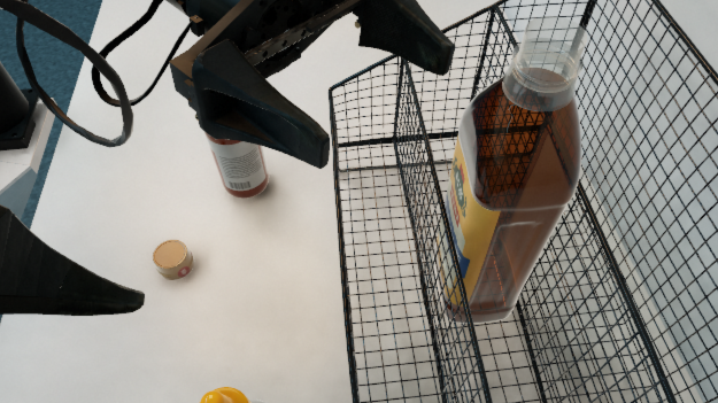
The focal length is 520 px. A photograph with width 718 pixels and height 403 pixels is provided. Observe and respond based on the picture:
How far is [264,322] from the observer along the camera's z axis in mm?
473

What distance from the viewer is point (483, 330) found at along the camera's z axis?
46.6cm

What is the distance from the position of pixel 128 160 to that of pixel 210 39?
376 mm

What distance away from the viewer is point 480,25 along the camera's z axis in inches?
29.06

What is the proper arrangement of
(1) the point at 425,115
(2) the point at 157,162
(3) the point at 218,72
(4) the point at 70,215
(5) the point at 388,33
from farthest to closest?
1. (1) the point at 425,115
2. (2) the point at 157,162
3. (4) the point at 70,215
4. (5) the point at 388,33
5. (3) the point at 218,72

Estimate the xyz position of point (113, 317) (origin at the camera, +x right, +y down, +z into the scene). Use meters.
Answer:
(-0.226, 0.107, 0.477)

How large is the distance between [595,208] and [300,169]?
0.320 meters

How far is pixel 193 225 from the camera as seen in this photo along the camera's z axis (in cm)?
53.8

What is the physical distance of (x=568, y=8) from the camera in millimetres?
577

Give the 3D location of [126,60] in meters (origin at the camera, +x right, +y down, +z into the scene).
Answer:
(-0.313, -0.191, 0.701)

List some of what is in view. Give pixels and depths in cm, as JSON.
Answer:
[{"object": "black wire rack", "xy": [480, 367], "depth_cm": 28.8}, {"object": "large brown seasoning bottle", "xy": [502, 226], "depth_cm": 31.0}]

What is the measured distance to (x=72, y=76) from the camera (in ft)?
6.021

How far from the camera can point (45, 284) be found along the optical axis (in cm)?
13.5

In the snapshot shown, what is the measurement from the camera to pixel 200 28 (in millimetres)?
301

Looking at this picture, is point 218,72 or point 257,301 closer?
point 218,72

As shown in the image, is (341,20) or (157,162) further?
(341,20)

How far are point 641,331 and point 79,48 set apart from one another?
0.287 meters

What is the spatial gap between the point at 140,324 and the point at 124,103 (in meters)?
0.287
